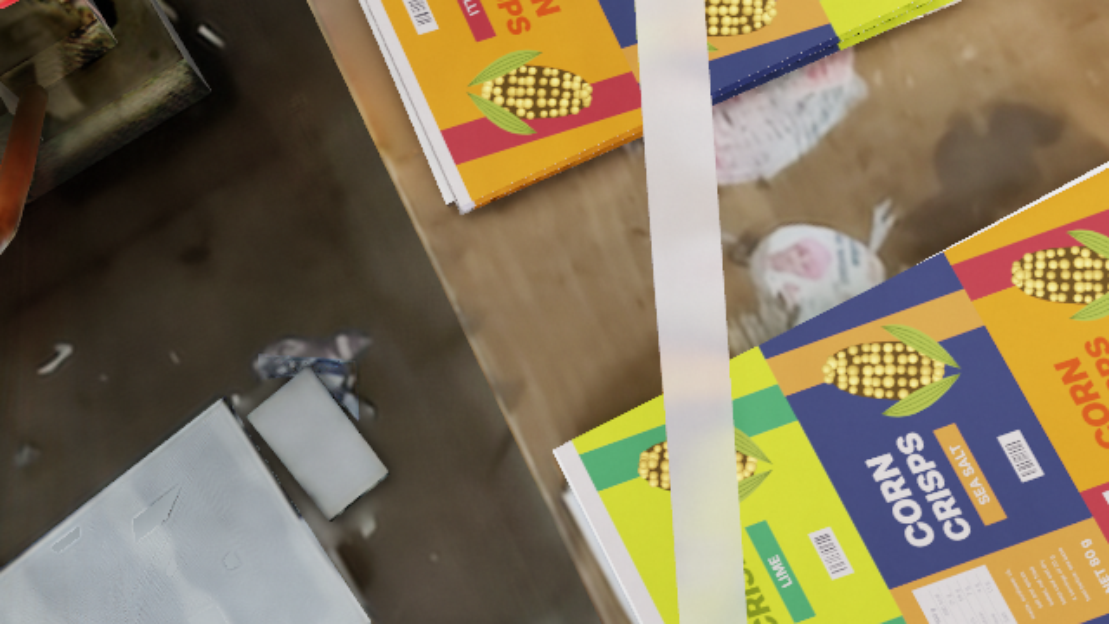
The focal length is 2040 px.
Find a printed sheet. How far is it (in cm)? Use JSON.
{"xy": [697, 215], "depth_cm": 121.8}
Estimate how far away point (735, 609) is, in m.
1.260
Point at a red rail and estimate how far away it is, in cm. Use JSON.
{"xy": [12, 200], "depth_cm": 164.4}
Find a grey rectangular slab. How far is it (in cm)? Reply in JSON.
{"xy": [311, 425], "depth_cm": 225.4}
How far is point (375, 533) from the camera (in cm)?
223.8
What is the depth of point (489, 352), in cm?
154.2
